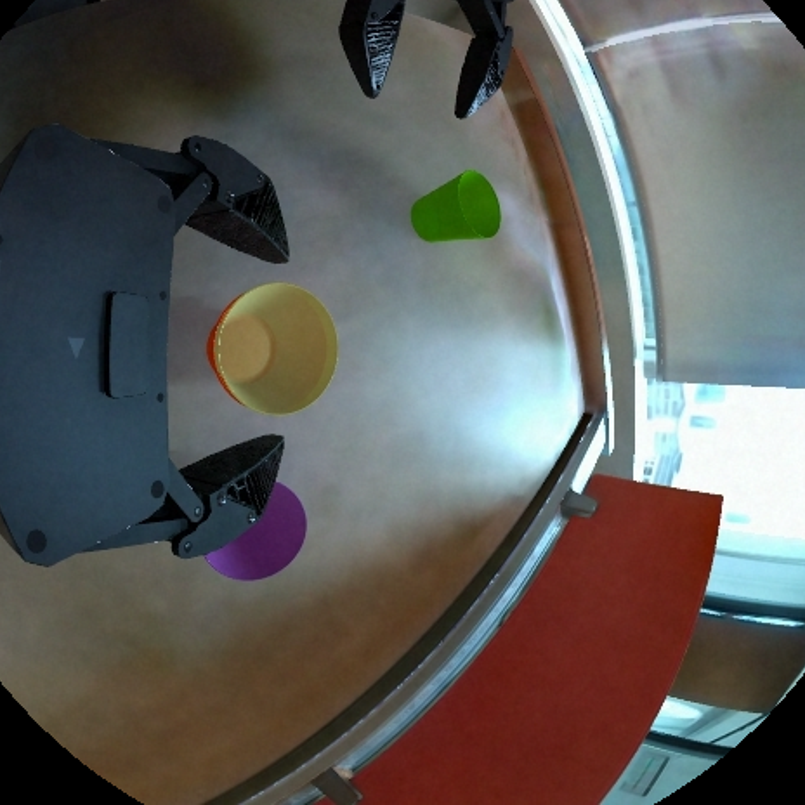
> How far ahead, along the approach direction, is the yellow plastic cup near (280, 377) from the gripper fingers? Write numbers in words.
fifty-two millimetres
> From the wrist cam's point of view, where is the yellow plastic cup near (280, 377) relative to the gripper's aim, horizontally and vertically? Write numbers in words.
thirty-six millimetres left / twenty millimetres down
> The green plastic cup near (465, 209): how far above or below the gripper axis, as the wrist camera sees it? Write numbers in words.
one hundred seventy-five millimetres up
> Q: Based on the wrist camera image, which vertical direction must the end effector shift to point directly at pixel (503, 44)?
up
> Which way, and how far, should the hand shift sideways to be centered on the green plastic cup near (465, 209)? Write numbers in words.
one hundred twelve millimetres right
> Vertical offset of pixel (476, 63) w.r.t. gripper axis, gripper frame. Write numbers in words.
two hundred thirty-six millimetres up
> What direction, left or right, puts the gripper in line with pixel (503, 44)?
right
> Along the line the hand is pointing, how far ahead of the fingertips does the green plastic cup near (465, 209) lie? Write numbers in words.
two hundred twenty-two millimetres
